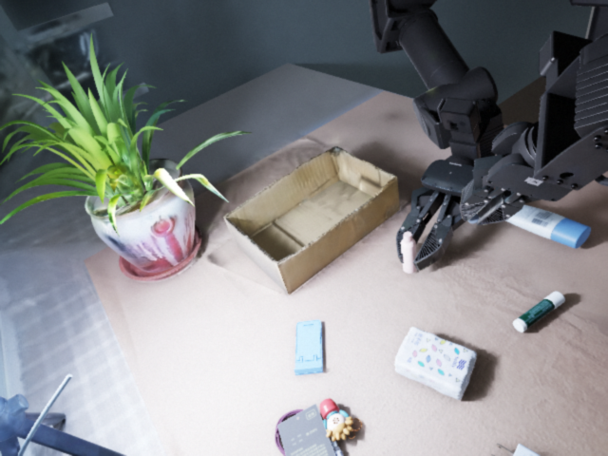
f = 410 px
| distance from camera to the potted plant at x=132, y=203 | 0.664 m |
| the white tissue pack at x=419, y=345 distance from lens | 0.496 m |
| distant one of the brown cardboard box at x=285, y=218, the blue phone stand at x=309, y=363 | the brown cardboard box |
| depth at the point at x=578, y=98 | 0.323 m |
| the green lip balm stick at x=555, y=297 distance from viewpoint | 0.515 m |
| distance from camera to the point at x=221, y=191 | 0.899 m |
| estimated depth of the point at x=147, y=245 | 0.661 m |
